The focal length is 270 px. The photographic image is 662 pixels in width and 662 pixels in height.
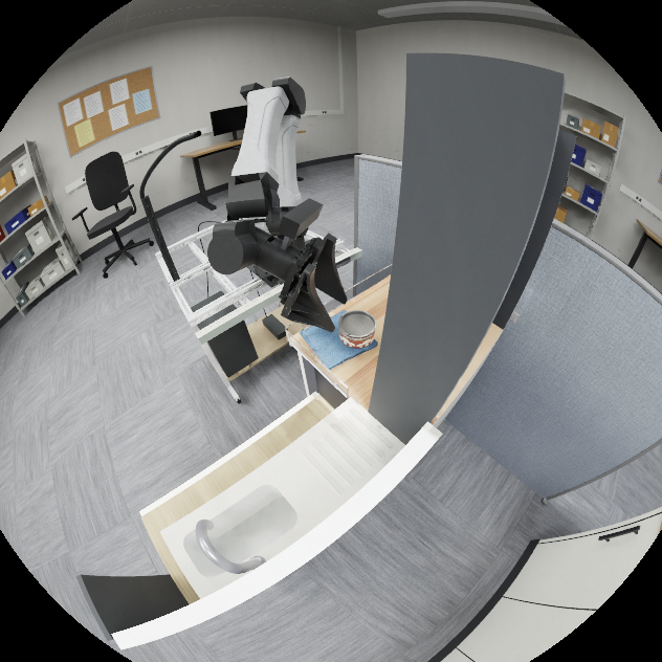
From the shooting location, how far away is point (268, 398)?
1.071 m

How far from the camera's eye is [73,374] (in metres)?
1.136

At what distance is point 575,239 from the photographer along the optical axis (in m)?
0.332

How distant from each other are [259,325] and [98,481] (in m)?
1.124

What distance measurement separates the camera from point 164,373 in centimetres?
116.0

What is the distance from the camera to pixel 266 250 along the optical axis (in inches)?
14.92

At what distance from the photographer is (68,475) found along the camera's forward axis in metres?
0.713

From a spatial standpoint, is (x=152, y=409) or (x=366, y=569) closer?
(x=366, y=569)

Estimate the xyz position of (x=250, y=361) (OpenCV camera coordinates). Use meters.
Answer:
(-0.337, 0.130, 1.080)

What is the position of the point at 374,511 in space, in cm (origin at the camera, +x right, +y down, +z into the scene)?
(14.7, 61.1, 74.7)

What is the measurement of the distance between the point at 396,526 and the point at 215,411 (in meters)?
0.843

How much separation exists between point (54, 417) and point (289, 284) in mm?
1787

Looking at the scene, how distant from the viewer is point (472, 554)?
588 millimetres

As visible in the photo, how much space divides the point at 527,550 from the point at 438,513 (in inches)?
16.34

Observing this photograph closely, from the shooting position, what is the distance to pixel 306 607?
513 millimetres

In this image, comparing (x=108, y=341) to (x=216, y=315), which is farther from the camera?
(x=108, y=341)

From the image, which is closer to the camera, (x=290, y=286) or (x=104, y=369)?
(x=290, y=286)

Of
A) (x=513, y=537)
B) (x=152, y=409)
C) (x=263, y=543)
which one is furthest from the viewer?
(x=152, y=409)

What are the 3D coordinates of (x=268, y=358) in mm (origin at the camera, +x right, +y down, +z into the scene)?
(-291, 130, 1215)

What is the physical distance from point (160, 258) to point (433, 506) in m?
1.286

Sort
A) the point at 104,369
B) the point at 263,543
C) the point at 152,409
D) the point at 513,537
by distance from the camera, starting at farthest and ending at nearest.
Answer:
the point at 104,369 > the point at 152,409 > the point at 513,537 > the point at 263,543

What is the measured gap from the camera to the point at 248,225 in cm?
34.2

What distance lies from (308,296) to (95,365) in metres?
1.667
